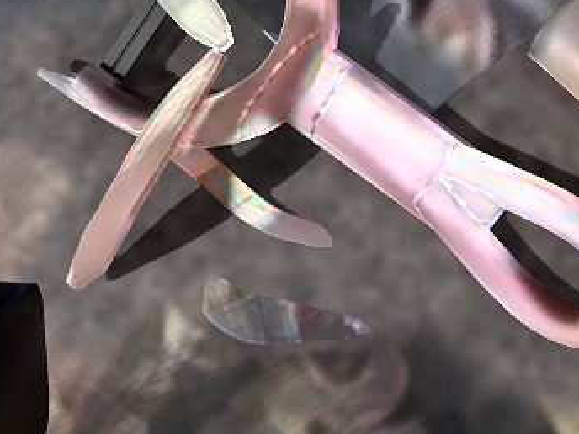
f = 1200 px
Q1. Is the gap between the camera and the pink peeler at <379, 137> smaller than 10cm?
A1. no

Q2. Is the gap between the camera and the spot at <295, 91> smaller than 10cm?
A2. no

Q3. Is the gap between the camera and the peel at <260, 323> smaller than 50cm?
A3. yes

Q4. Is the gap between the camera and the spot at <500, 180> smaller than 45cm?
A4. yes

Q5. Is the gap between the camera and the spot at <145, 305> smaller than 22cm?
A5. no

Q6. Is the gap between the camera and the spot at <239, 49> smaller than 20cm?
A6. no

